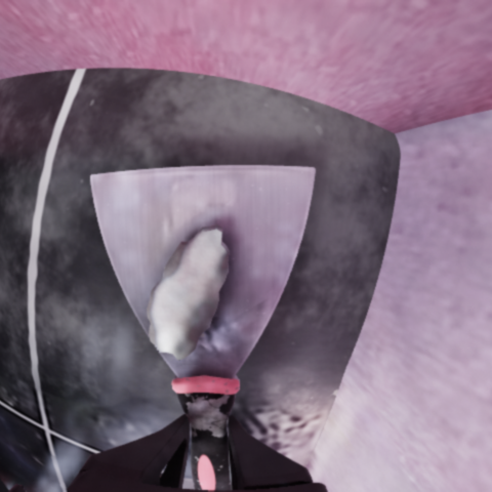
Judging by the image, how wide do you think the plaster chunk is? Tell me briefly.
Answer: Somewhere near 23 millimeters.
